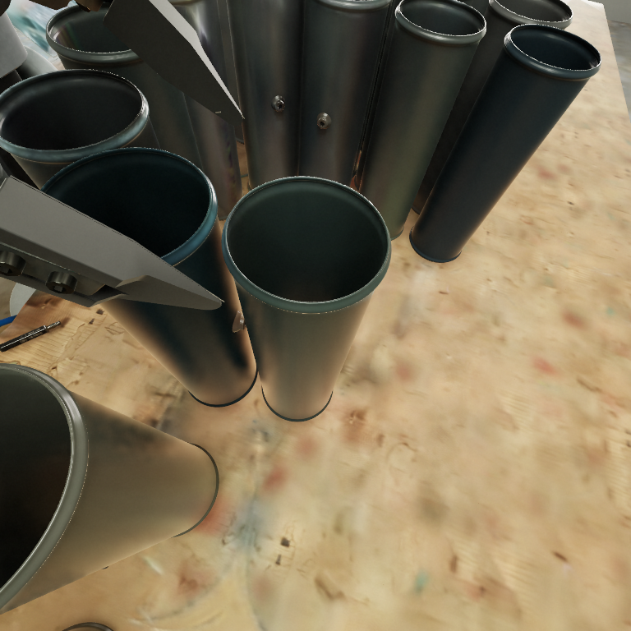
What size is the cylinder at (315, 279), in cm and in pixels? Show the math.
True span: about 14.1 cm
Endpoints: (287, 177), (341, 369)
Span in pixels = sqrt((341 - 287)^2 + (369 - 177)^2) = 199 px
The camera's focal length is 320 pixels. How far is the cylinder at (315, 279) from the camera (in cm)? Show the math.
Distance from the camera = focal length * true span / span in pixels = 320 * 14.1 / 199 = 22.7 cm
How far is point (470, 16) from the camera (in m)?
0.326
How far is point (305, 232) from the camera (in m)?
0.225
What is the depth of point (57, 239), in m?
0.070
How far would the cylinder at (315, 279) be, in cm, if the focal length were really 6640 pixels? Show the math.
Distance from the camera = focal length * true span / span in pixels = 6640 * 14.1 / 199 = 470.5 cm
